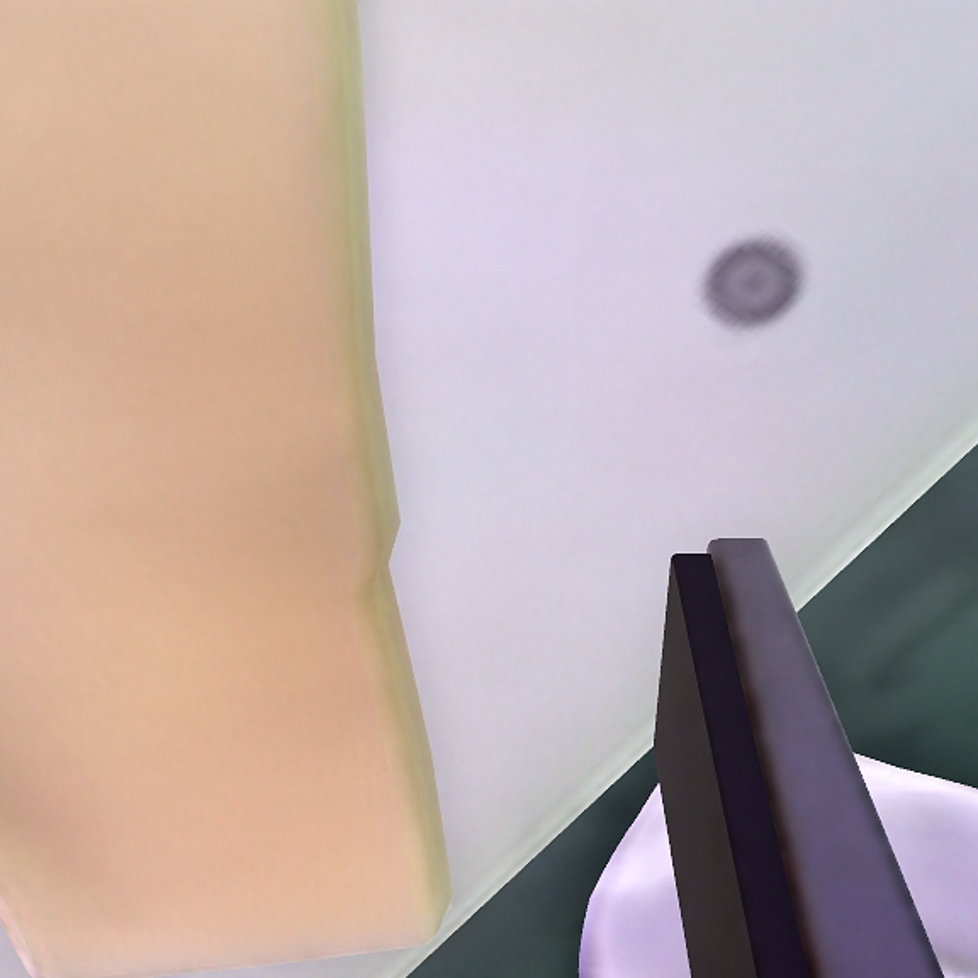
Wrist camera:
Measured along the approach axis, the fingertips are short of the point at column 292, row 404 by 2.0 centimetres.
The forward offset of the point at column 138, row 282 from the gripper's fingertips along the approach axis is 1.9 centimetres.
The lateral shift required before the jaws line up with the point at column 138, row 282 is 1.2 centimetres left.
